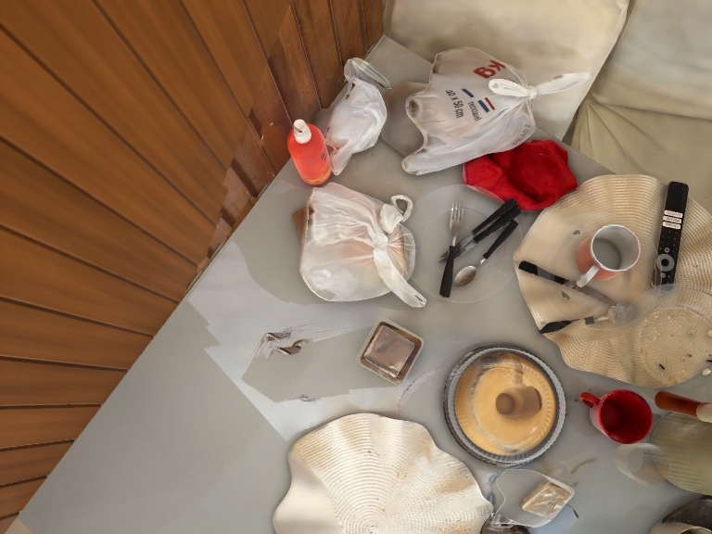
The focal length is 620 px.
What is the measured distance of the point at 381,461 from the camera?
43.97 inches

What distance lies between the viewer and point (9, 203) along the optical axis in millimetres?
665

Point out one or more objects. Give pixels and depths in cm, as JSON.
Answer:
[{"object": "clear food package", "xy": [548, 495], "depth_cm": 104.4}, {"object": "tied white plastic bag", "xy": [485, 121], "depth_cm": 110.4}, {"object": "red cloth", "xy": [536, 182], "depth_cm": 118.2}, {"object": "crumpled white plastic bag", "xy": [355, 118], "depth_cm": 113.5}]

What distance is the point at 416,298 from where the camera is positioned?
3.763 feet

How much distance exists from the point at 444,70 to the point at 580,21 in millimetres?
250

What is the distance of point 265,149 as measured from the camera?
1140 mm

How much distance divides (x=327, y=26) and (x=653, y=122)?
924mm

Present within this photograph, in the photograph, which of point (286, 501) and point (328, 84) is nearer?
point (286, 501)

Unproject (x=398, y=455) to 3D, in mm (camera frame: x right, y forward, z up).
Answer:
(75, 1115, -337)

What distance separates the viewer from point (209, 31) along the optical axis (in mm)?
787

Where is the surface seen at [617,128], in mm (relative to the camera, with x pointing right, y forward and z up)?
(651, 1551, 345)

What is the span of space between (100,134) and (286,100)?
1.418 feet

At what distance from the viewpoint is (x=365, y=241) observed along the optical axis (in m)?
1.105

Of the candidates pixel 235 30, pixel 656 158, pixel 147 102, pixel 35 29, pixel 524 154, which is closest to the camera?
pixel 35 29

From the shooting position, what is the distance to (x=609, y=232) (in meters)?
1.112

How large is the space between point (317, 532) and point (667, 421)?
2.086 feet

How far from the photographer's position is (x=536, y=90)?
3.626 ft
